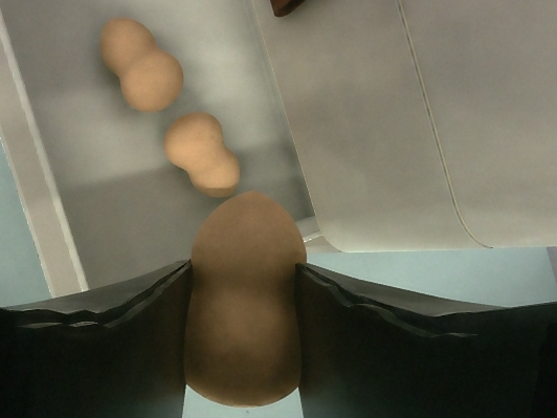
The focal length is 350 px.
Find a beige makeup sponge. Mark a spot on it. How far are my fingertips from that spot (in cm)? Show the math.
Where the fingertips would meet: pixel (238, 254), depth ≈ 10.4 cm
Beige makeup sponge: pixel (241, 366), depth ≈ 7.9 cm
Ahead = object depth − fingertip depth = 7.9 − 10.4 = -2.5 cm
Right of the fingertips ≈ 0.0 cm
Down from the fingertips ≈ 2.2 cm
Distance = √(ahead² + right² + down²) = √((-2.5)² + 0.0² + 2.2²) = 3.3 cm
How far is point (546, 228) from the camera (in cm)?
11.4
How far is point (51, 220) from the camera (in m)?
0.138
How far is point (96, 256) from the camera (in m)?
0.206
